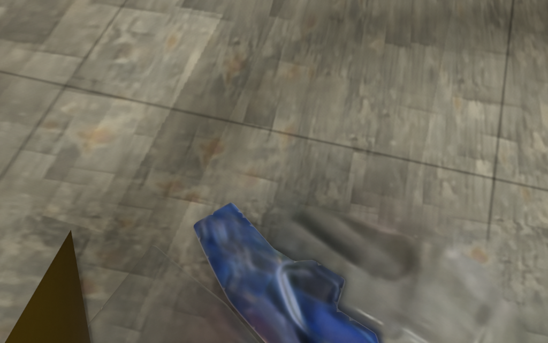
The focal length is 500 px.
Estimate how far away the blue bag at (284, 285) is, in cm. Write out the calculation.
Physical span ≈ 9.2 cm
Endpoints: (254, 331), (302, 260)
Span in the image = √((302 − 254)² + (331 − 260)²) = 86 px
Depth = focal length × physical span ÷ span in the image = 500 × 9.2 ÷ 86 = 53.5 cm
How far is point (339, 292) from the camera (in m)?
0.529
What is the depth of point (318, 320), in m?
0.504
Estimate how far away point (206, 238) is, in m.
0.558
